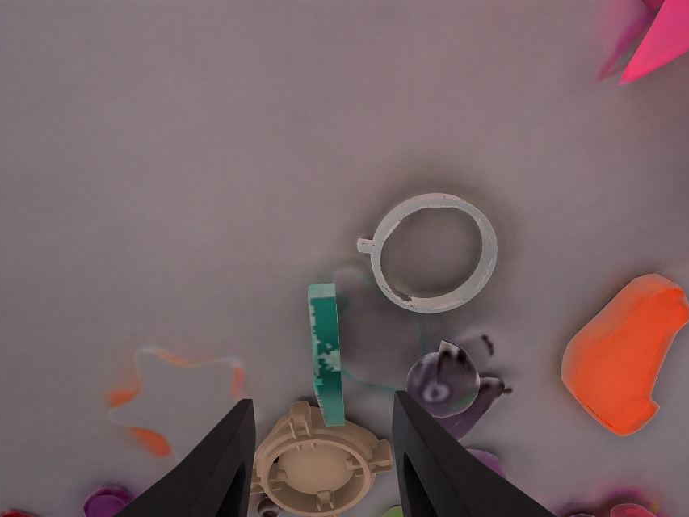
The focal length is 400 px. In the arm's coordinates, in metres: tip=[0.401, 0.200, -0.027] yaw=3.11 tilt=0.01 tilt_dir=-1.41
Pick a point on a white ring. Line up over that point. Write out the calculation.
White ring: at (487, 263)
Spot straight below the gripper: (323, 386)
Offset right in the picture ≈ 0.055 m
Offset up in the picture ≈ 0.027 m
Picture right, in the arm's axes = (cos(yaw), sin(yaw)) = (cos(3.11), sin(3.11)) = (-1.000, 0.032)
Picture up, in the arm's axes = (-sin(yaw), cos(yaw)) = (-0.032, -1.000)
Move = offset right * picture right + offset up * picture up = 0.055 * (-1.000, 0.032) + 0.027 * (-0.032, -1.000) = (-0.056, -0.025) m
Goal = tip + move = (0.401, 0.200) + (-0.056, -0.025) = (0.345, 0.175) m
Distance to move = sqrt((-0.056)^2 + (-0.025)^2) = 0.061 m
Lined up to begin with (within 0.02 m)? 0.061 >= 0.02, so no
